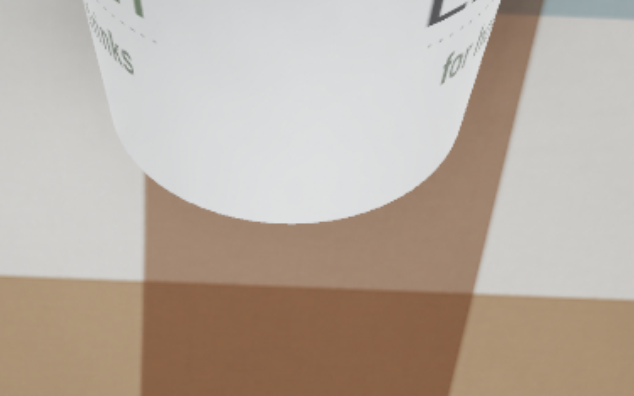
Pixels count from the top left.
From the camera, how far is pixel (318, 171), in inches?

6.2 inches.

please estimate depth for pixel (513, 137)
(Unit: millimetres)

224 millimetres.

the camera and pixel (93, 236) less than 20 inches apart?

Yes.

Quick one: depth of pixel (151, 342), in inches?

10.0 inches.

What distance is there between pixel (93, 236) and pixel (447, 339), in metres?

0.074 metres.

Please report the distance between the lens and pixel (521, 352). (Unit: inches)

10.3 inches.

